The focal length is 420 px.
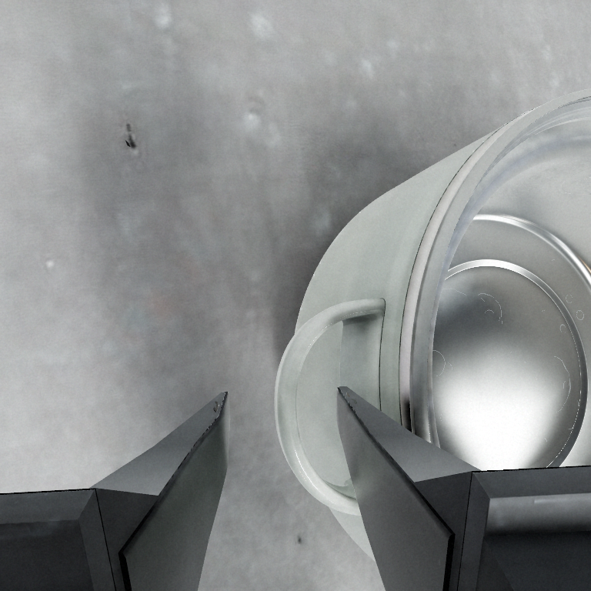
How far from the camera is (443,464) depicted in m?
0.084

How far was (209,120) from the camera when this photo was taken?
0.261 metres

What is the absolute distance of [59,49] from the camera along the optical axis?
239 millimetres

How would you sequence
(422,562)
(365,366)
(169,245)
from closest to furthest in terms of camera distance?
(422,562) < (365,366) < (169,245)

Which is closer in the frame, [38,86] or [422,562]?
[422,562]

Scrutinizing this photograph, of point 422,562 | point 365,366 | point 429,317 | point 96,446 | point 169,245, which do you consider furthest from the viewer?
point 169,245

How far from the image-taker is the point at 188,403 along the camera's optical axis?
0.236m

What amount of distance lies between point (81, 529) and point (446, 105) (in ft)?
1.144

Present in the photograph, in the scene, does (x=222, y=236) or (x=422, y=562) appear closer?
(x=422, y=562)

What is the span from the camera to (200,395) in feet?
0.781

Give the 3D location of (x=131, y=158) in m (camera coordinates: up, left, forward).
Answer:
(0.080, 0.096, 0.244)

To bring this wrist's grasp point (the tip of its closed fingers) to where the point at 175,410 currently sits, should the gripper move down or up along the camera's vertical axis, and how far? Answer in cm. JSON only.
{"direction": "down", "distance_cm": 2.8}

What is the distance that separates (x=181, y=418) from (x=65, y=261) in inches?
4.20

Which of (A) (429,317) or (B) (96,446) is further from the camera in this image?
(B) (96,446)

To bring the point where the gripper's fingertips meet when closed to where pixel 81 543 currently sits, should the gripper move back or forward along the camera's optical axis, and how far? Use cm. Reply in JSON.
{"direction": "back", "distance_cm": 8.2}

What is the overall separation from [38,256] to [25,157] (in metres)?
0.056

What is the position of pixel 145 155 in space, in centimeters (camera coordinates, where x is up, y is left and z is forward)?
(8.3, 8.9, 24.6)

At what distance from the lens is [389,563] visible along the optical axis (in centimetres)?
9.1

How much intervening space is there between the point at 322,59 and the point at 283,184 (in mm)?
99

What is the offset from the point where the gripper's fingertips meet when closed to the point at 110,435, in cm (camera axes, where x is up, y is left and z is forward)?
(-3.9, 9.5, 8.8)

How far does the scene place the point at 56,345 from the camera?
0.721 feet

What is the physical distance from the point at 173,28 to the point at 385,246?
0.695ft

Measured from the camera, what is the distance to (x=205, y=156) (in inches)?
10.11

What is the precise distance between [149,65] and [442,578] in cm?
28.6

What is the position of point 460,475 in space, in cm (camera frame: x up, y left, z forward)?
(-2.7, -2.4, 6.2)

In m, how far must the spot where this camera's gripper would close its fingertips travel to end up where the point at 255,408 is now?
0.118

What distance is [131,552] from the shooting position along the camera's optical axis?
2.53 inches
